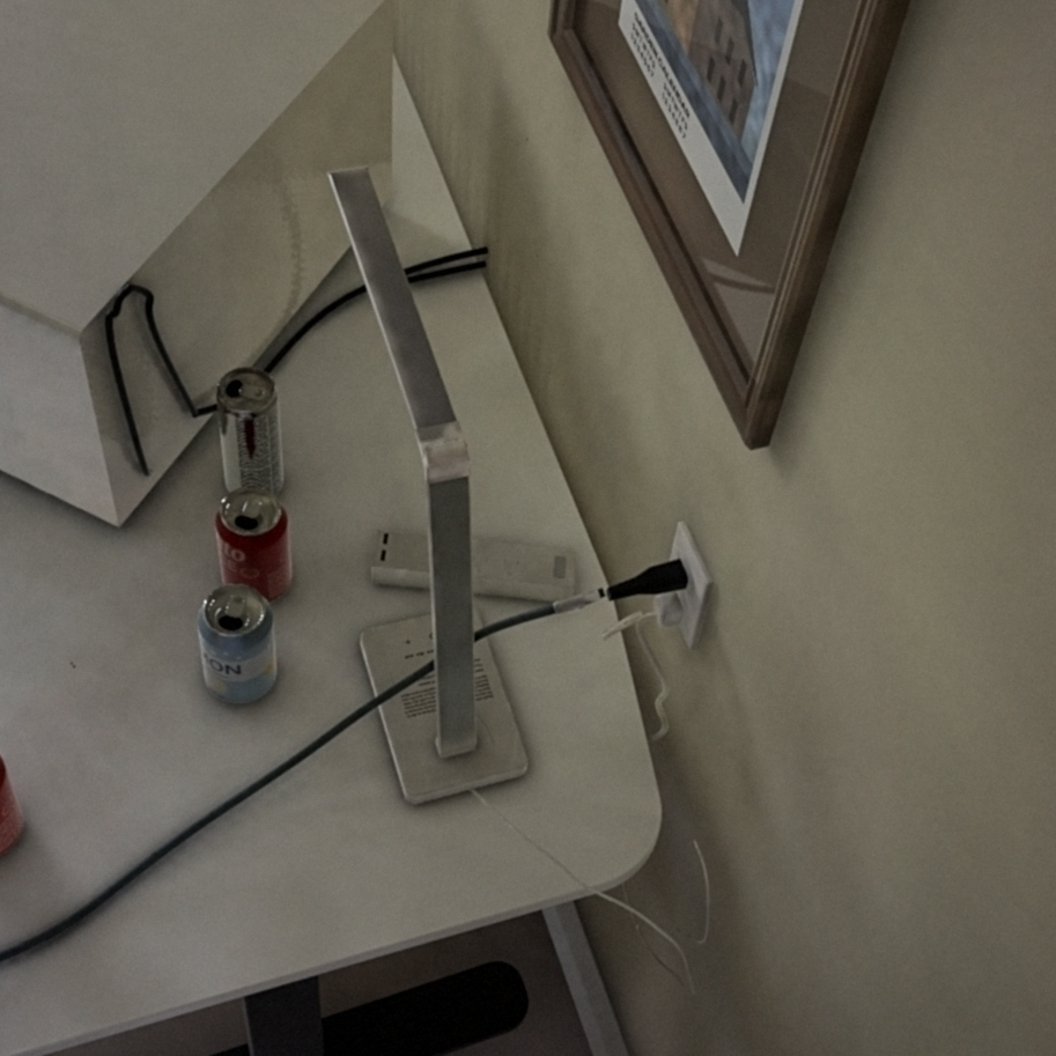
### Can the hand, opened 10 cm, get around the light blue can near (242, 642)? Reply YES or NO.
YES

